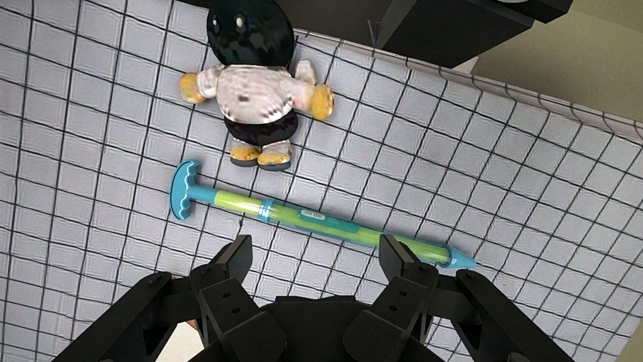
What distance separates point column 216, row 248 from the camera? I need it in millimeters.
305 millimetres
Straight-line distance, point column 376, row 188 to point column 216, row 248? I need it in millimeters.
240 millimetres
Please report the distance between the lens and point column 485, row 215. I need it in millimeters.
308 millimetres
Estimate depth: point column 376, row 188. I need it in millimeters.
296 millimetres
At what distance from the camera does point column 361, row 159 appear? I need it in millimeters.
288 millimetres
